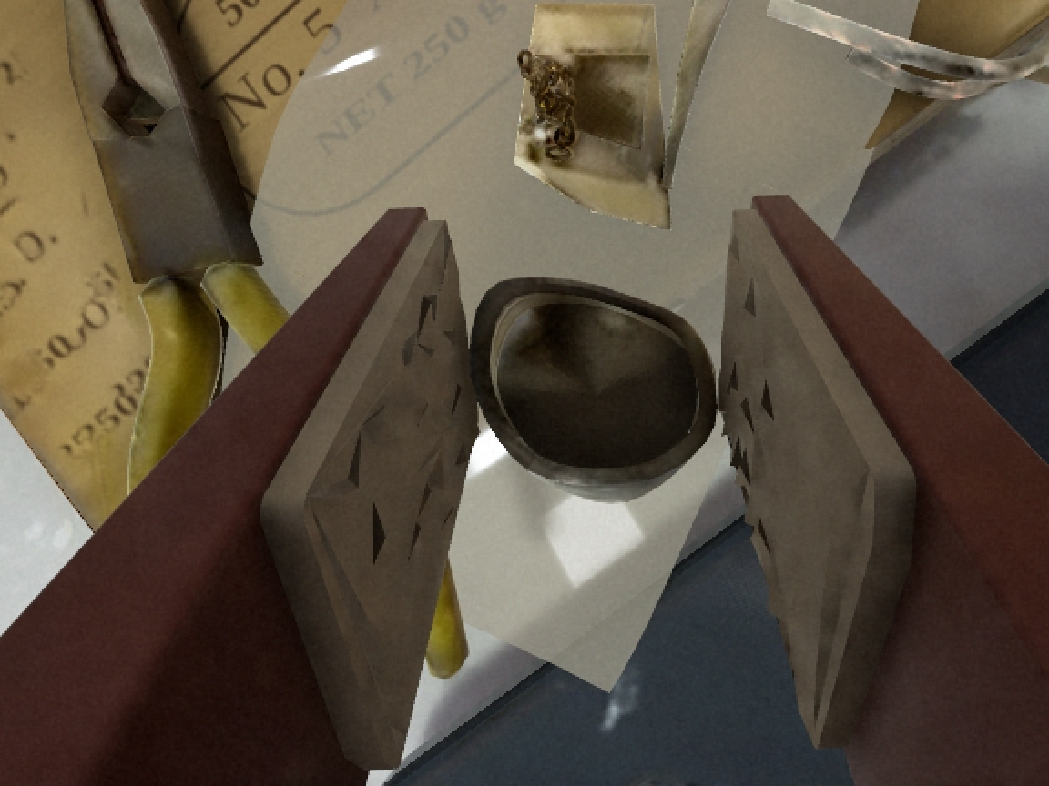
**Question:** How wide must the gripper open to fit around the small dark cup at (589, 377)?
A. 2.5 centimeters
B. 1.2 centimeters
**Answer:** A

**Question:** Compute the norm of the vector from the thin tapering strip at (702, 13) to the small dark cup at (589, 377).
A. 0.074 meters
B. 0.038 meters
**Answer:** A

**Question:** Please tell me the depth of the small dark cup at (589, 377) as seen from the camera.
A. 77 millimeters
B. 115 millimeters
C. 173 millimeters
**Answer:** A

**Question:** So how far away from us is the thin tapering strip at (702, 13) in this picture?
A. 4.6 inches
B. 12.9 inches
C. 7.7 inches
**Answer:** A

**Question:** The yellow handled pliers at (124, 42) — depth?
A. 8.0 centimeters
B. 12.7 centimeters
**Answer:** B

